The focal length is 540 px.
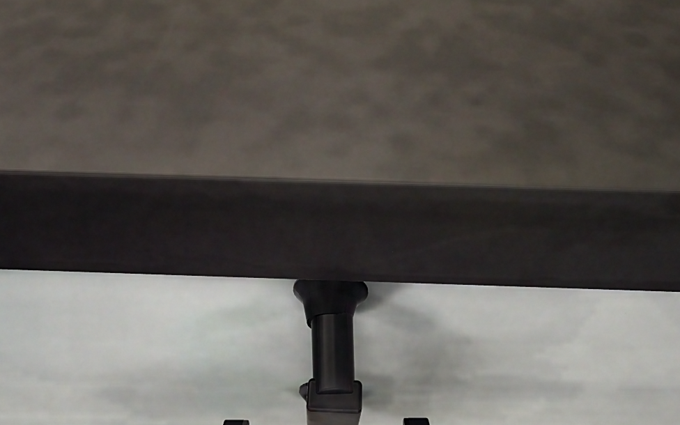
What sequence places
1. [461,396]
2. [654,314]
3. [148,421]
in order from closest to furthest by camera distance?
[654,314] → [461,396] → [148,421]

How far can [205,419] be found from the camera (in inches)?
9.28

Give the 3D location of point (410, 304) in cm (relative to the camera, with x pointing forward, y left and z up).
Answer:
(14.5, -1.9, -2.4)

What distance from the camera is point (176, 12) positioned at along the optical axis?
0.133 meters

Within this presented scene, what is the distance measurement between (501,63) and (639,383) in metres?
0.128

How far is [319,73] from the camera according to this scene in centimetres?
11.8

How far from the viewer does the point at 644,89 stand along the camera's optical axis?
0.113 metres

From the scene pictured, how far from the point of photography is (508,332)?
0.512 feet

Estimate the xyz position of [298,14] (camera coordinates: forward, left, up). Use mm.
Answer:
(132, 10, 49)

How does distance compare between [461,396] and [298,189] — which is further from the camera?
[461,396]

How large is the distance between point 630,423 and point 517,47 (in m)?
0.170

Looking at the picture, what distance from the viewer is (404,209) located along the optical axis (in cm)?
10.4

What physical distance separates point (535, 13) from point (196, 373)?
0.517 ft

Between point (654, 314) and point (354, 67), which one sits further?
point (654, 314)

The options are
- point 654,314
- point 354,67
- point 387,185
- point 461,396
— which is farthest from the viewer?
point 461,396

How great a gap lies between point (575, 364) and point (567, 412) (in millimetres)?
48

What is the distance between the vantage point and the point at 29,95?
114mm

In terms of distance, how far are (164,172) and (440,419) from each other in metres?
0.168

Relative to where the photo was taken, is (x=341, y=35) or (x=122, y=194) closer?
(x=122, y=194)

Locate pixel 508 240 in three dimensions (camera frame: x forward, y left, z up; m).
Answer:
(0.110, -0.035, -0.006)

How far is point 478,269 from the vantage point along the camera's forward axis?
0.120 m

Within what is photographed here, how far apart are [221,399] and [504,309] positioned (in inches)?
4.84

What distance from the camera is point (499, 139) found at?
10.5 cm
